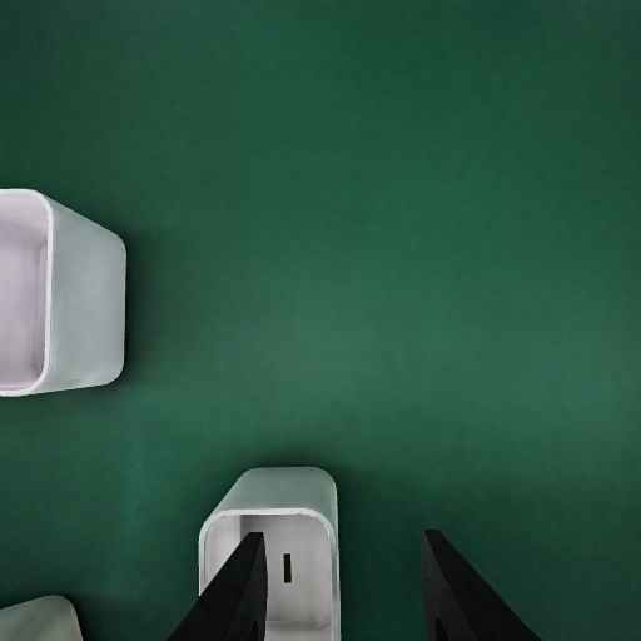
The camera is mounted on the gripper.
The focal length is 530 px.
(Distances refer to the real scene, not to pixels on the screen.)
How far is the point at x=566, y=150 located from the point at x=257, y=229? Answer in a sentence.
I get 95 mm.
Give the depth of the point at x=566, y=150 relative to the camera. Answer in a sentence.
It's roughly 156 mm from the lens.
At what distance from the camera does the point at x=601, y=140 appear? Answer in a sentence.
I'd estimate 156 mm.
